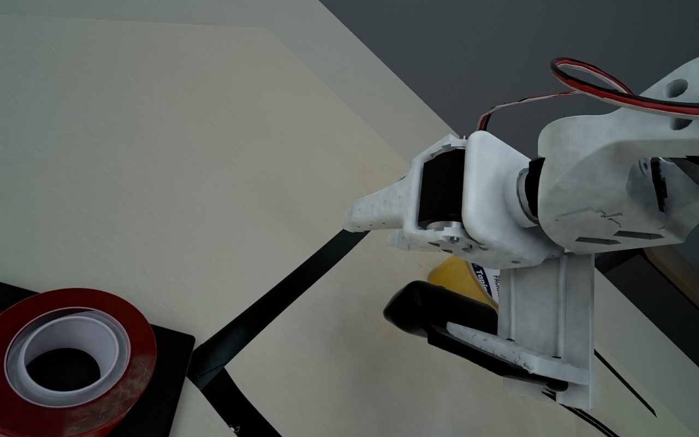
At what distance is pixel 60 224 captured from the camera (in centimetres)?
20.0

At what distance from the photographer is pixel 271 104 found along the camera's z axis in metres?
0.412

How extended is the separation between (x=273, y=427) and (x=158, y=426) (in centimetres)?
5.9

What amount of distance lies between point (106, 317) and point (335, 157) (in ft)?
0.982

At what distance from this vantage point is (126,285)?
20.0cm

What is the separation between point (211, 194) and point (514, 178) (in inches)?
8.08

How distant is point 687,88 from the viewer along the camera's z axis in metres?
0.102

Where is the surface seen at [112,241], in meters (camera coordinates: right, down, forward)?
(-0.129, 0.013, 0.210)

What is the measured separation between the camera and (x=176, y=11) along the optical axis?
17.41 inches

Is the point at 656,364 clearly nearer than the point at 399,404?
No

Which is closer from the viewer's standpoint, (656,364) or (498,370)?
(498,370)

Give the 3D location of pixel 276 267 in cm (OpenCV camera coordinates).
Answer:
(-5.1, 3.4, 27.0)

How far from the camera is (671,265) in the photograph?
1.627 meters

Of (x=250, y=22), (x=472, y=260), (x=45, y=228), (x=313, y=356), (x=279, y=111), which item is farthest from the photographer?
(x=250, y=22)

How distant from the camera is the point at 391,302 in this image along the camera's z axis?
0.178 m

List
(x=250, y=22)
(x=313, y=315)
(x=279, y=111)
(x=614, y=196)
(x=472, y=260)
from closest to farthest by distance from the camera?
1. (x=614, y=196)
2. (x=472, y=260)
3. (x=313, y=315)
4. (x=279, y=111)
5. (x=250, y=22)

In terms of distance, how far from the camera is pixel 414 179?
6.91 inches

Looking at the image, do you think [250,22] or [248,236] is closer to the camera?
[248,236]

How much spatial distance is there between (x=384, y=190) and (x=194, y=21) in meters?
0.396

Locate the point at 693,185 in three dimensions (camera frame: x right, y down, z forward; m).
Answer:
(0.114, -0.011, 0.128)

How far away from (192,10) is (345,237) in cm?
35.3

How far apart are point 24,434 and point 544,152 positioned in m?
0.188

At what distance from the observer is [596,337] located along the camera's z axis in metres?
0.576
